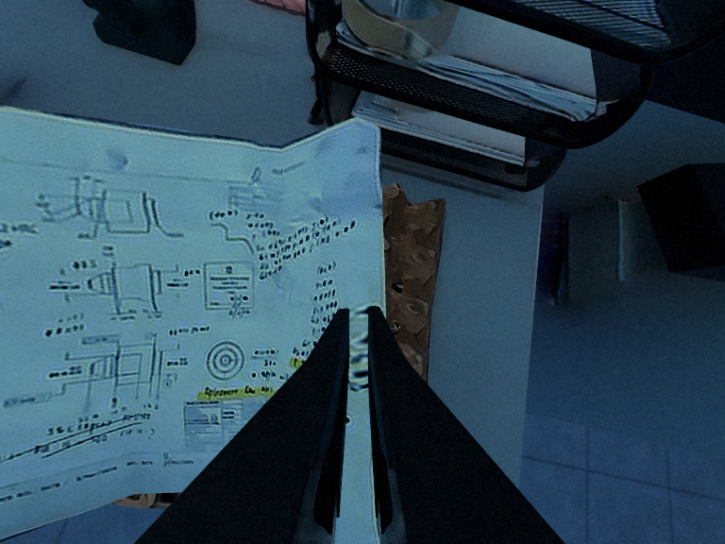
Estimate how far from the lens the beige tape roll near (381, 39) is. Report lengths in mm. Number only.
159
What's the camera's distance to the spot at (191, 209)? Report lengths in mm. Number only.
128
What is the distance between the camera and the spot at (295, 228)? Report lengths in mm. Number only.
131
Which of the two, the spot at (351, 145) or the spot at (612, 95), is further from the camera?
spot at (612, 95)
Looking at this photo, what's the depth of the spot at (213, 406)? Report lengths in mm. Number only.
127
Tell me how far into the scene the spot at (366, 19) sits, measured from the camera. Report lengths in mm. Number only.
152
